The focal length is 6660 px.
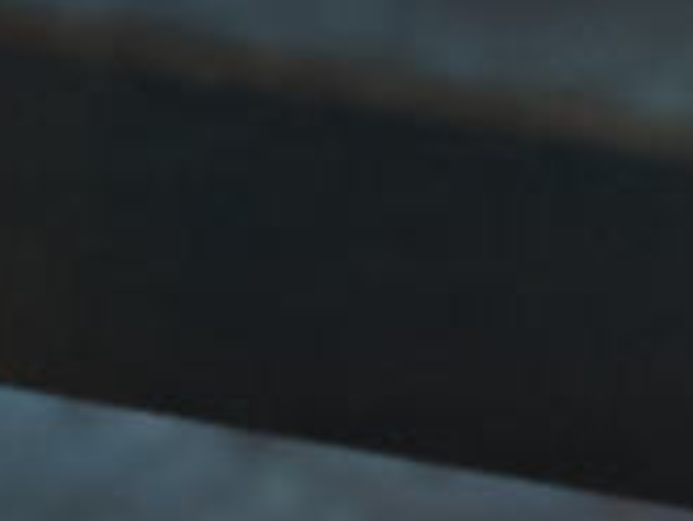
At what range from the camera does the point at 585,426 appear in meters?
0.534

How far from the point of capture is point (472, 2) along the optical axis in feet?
1.730

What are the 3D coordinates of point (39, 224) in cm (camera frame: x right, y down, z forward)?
(-2.4, -0.3, 53.0)

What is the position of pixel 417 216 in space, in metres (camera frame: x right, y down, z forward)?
(0.006, -0.003, 0.524)

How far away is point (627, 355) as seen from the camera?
530 mm

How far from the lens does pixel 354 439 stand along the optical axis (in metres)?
0.538

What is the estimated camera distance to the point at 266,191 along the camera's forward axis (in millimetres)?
525

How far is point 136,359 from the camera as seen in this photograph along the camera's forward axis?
0.536 m

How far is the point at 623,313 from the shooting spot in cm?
52.7

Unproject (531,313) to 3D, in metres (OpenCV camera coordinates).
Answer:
(0.015, 0.004, 0.528)

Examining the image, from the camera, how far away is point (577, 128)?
519 mm

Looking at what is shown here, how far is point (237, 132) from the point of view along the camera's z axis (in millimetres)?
522
